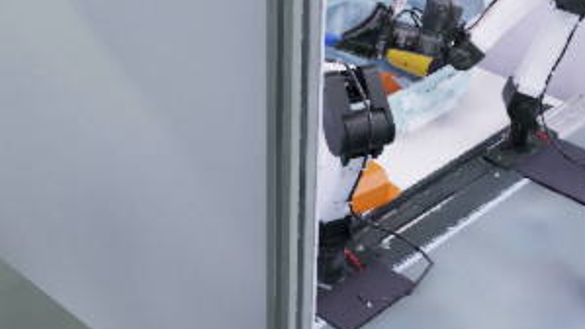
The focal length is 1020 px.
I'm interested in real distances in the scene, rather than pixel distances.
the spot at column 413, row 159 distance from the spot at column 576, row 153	0.4 metres.
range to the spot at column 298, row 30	1.1 metres.
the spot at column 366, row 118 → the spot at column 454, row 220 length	0.5 metres.
